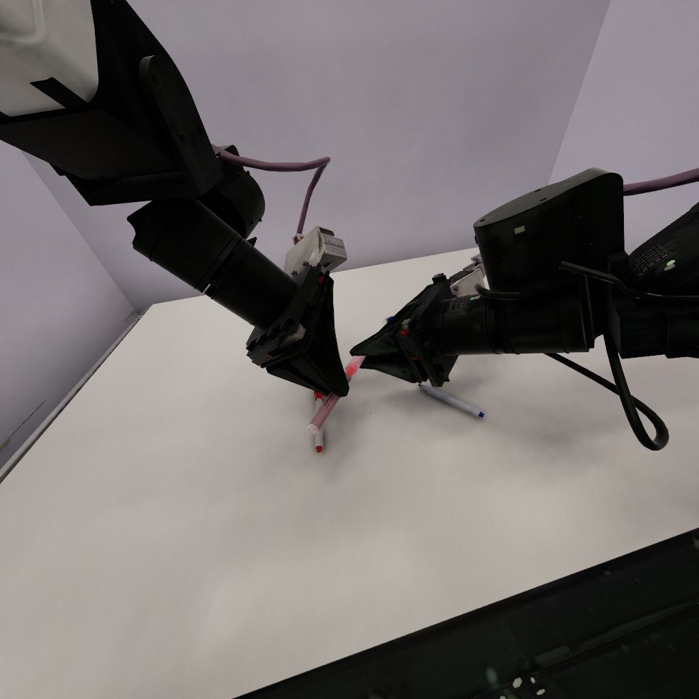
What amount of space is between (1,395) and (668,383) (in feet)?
3.10

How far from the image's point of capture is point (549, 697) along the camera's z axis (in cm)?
15.7

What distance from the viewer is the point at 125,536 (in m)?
0.25

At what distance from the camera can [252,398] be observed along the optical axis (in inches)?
14.73

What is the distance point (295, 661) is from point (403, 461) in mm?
172

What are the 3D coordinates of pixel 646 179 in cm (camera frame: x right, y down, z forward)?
(63.8, -36.5, 53.6)

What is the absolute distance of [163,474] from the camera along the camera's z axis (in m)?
0.29

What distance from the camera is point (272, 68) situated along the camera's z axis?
1.598 feet

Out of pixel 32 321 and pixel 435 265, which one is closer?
pixel 32 321

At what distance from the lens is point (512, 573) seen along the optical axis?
0.661 ft

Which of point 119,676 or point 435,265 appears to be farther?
point 435,265

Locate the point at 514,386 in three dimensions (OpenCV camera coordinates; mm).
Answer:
(230, 52, 349)

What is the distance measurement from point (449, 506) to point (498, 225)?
0.24 metres

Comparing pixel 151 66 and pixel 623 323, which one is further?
pixel 623 323

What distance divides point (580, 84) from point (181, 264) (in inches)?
39.46

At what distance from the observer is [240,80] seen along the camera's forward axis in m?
0.49

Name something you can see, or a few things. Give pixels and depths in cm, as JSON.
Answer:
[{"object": "pink pen", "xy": [312, 429], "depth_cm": 22.5}]

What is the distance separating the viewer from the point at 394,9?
47.7 centimetres
